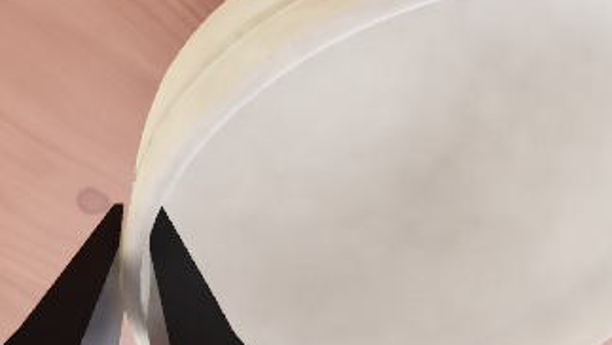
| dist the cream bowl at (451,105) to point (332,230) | 4.7 cm |
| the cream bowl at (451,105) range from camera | 17.6 cm |
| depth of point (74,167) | 18.2 cm |
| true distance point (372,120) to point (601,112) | 5.1 cm |
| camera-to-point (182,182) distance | 15.5 cm |
